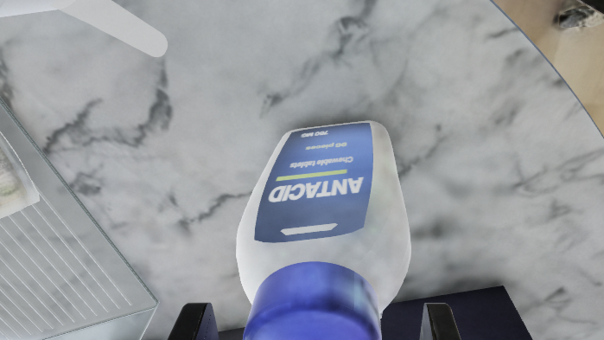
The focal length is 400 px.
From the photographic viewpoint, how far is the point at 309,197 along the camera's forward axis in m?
0.151

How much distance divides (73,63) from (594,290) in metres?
0.358

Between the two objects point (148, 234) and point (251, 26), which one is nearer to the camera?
point (251, 26)

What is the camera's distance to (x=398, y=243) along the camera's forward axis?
139 mm

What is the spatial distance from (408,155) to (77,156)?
0.645 feet

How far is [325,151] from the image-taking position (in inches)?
7.44

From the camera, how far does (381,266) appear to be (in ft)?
0.429

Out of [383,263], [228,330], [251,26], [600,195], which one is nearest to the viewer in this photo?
[383,263]

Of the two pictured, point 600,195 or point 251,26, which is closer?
point 251,26

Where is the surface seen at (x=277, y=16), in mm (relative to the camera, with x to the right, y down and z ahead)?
(-12, -77, 203)

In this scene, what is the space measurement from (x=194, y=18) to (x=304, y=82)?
0.064m

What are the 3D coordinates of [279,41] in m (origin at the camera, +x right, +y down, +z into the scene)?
(-0.011, -0.067, 0.208)

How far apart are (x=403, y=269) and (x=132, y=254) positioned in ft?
0.683

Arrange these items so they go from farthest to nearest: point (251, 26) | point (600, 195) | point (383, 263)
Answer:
point (600, 195)
point (251, 26)
point (383, 263)

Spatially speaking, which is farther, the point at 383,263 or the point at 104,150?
the point at 104,150

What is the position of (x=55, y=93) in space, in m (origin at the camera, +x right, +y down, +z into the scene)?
(-0.135, -0.043, 0.235)

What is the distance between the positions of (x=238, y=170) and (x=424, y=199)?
115 millimetres

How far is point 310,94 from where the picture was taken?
0.220 m

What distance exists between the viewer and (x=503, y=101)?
210 mm

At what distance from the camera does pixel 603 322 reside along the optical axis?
278 mm

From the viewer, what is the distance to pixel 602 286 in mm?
263

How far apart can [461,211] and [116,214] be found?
221mm

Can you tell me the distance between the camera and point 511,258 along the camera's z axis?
0.259 m
